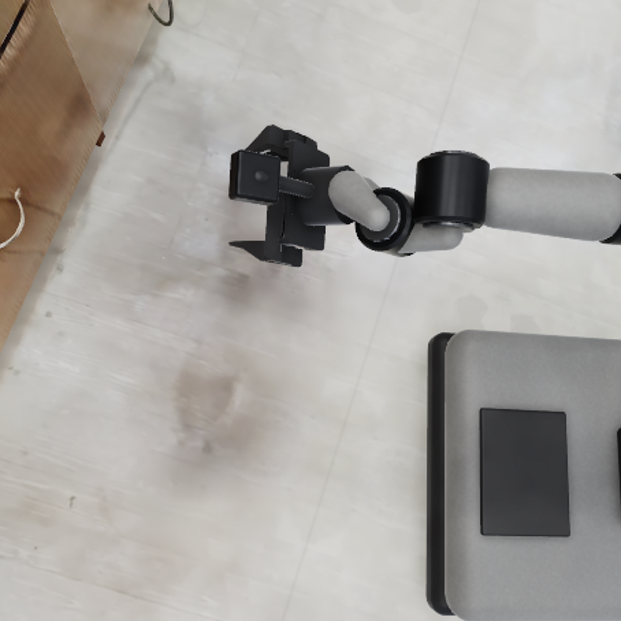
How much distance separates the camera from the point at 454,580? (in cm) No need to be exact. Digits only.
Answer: 92
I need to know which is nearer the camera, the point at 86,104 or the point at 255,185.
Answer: point at 255,185
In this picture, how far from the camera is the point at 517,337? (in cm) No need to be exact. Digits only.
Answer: 101
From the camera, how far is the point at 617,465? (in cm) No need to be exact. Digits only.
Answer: 97
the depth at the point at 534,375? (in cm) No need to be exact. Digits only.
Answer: 99
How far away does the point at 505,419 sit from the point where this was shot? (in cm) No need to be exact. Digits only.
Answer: 96
